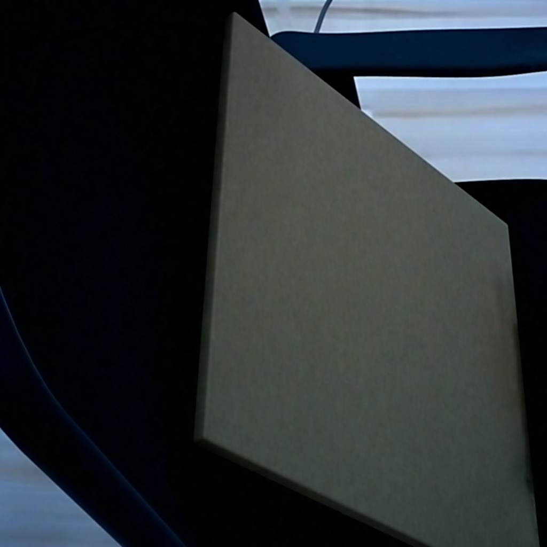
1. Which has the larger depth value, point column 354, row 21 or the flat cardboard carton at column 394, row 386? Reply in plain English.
Point column 354, row 21 lies farther out.
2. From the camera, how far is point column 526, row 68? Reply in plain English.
Close to 92.3 cm.
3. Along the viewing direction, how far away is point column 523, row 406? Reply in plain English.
Its depth is about 91.1 cm.
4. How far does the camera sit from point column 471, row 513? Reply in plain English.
The camera is 80.2 cm from point column 471, row 513.
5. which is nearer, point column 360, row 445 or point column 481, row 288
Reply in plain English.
Point column 360, row 445, by the look of it.
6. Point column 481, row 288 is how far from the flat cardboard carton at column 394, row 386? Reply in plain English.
Around 18.3 cm.
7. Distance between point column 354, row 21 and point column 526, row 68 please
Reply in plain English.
It's about 93.0 cm.
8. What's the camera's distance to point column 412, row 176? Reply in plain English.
It's 91.9 cm away.
